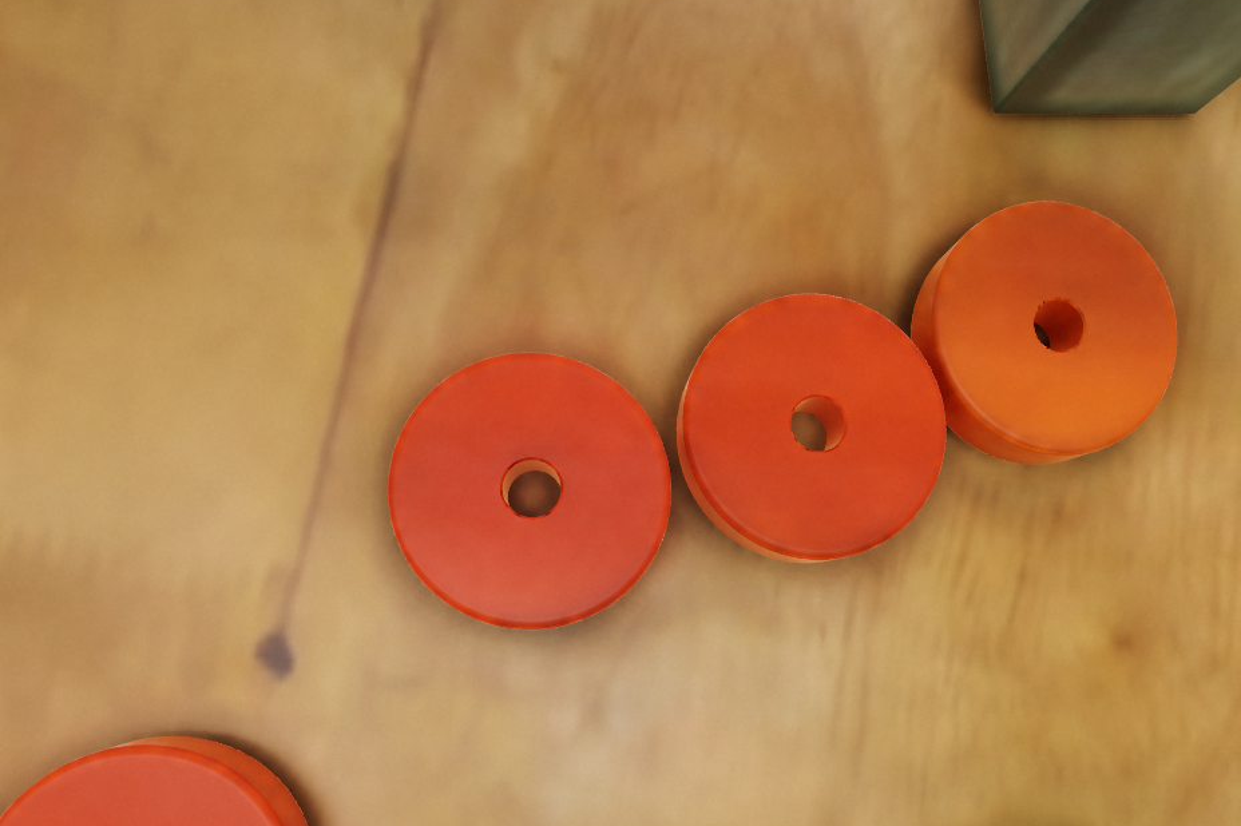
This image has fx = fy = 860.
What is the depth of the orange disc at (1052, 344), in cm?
12.3
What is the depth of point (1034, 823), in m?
0.13
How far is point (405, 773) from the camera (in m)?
0.12
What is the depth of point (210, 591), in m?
0.12
